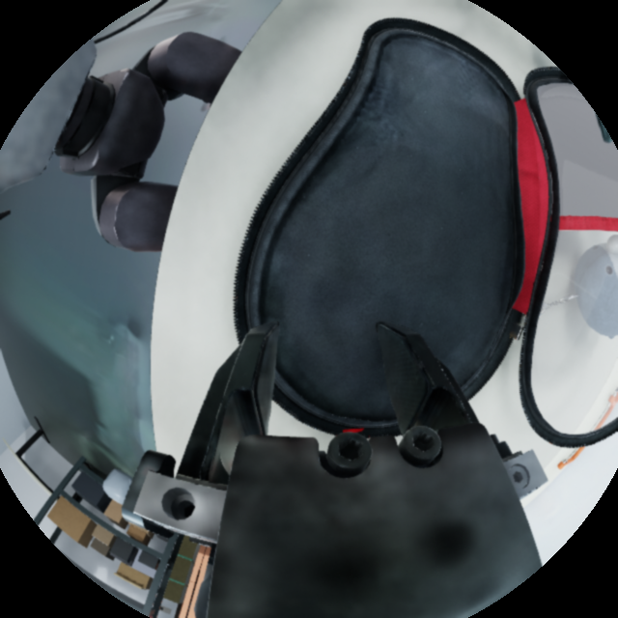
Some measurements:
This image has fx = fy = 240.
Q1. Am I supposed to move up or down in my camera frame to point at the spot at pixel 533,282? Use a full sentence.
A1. As shown by the wrist cam, the gripper reaches the spot at pixel 533,282 in aim by moving up.

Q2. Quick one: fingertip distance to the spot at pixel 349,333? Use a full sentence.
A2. Measured from the fingertips, the spot at pixel 349,333 is 1.1in away.

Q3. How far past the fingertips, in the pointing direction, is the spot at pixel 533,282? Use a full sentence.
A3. Only counting the approach direction, the spot at pixel 533,282 is forward of the fingertip plane by 0.2in.

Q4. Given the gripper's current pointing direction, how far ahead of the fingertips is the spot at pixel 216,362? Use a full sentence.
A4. Depth-wise, along the approach, the spot at pixel 216,362 lies in front of the fingers by 0.7in.

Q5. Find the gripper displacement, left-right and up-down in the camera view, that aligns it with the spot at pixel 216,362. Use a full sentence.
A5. Centering the claw on the spot at pixel 216,362 means moving it 2.7in left and 1.6in down.

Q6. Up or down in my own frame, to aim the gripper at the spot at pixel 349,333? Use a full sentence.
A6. In the end effector's frame, pointing straight at the spot at pixel 349,333 requires the gripper to move down.

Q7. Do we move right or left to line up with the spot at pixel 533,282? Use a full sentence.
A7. From the hand's current position, the spot at pixel 533,282 is to the right.

